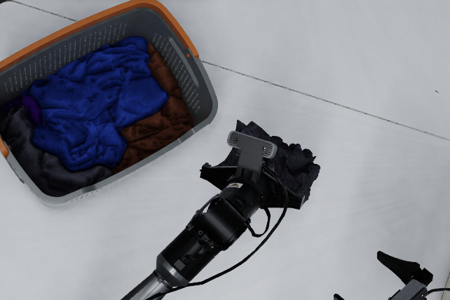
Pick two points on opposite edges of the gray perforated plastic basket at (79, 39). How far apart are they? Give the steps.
True size ≈ 27.7 cm
Opposite edges: (62, 28), (134, 173)
Apparent size = √((134 - 62)² + (173 - 28)²) = 162 px
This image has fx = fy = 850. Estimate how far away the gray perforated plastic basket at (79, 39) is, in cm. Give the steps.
Distance from the camera = focal length × true size / apparent size = 850 × 27.7 / 162 = 145.3 cm
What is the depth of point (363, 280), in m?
1.77
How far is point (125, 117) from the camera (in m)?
1.62
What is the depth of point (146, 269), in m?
1.65
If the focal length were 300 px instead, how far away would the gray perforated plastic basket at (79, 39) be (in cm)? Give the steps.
Distance from the camera = focal length × true size / apparent size = 300 × 27.7 / 162 = 51.3 cm
